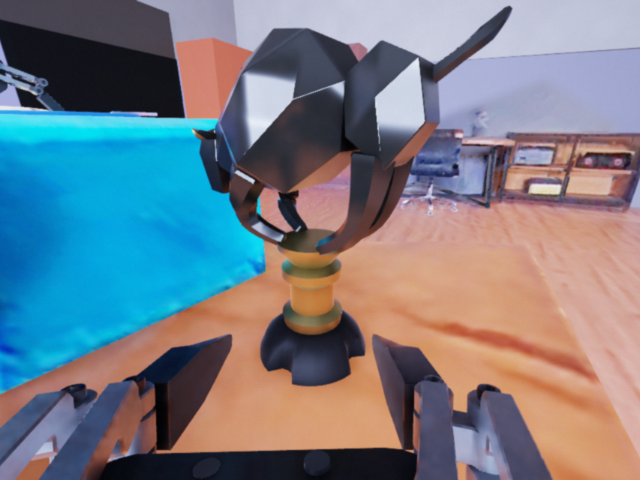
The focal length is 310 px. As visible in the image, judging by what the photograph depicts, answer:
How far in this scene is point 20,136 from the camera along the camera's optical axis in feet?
0.582

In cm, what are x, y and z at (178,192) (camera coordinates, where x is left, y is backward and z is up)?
(11.5, -25.3, 3.9)

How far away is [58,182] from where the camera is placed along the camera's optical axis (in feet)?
0.636

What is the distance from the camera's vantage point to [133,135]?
22.1 centimetres

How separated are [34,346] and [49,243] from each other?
0.068 meters

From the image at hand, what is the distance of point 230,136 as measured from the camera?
161mm

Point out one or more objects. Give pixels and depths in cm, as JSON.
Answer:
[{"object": "black faceted sculpture", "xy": [285, 104], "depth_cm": 14.1}]

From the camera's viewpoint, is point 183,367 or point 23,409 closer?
point 23,409

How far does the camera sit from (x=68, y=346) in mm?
215

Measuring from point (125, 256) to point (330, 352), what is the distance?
0.548ft

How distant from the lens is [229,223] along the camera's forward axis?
0.973 ft

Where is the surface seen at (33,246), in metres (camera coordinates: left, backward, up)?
(0.175, -0.191, -0.004)

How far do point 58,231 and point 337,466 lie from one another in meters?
0.227

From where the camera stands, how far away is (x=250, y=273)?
0.330m

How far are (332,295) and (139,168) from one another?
169 millimetres

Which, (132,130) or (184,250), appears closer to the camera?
(132,130)

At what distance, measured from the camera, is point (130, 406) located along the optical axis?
0.230 feet

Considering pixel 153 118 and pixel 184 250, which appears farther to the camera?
pixel 184 250
